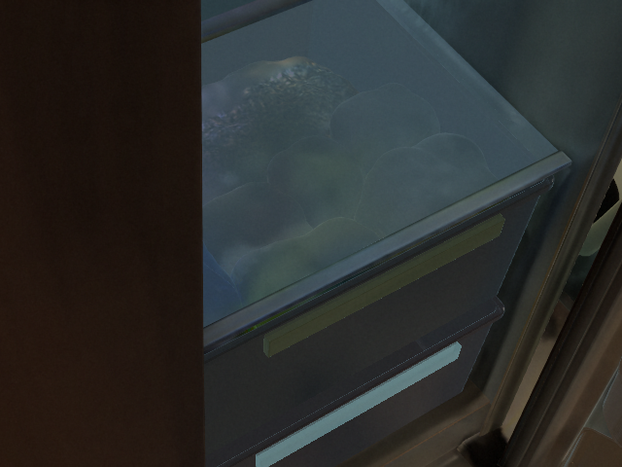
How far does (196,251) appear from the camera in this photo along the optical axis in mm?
596

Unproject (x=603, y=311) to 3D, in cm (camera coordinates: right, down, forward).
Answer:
(31.0, 8.3, 114.9)

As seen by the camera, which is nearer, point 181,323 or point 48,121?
point 48,121

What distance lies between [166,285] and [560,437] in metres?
0.775

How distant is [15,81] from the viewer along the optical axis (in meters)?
0.431

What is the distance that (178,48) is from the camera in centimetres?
47.3

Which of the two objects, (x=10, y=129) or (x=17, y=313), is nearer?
(x=10, y=129)

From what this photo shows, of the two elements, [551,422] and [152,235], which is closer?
[152,235]

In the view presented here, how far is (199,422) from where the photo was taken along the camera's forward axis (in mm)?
753

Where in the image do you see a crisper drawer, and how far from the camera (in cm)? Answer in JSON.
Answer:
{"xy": [438, 296], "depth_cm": 114.4}

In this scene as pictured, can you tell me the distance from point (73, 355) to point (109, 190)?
128 mm

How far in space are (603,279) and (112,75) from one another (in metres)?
0.760

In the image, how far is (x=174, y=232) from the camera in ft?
1.872

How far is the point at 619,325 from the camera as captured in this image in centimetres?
107.2

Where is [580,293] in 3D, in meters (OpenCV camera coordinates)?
(0.286, 0.063, 1.149)

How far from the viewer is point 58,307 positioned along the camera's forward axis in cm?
55.9

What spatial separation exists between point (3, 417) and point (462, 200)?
54.7cm

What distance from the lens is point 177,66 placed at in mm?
481
